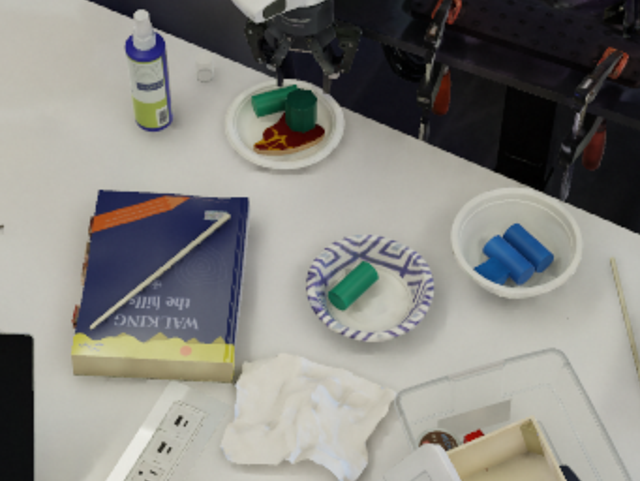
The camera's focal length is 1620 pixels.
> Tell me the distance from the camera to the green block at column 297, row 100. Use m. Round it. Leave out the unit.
2.1
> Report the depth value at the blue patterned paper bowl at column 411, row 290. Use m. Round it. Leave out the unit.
1.9
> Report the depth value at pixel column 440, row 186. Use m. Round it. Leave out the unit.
2.0
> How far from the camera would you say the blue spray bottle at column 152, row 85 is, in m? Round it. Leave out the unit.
2.0
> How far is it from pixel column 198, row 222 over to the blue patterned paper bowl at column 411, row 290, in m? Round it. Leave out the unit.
0.3
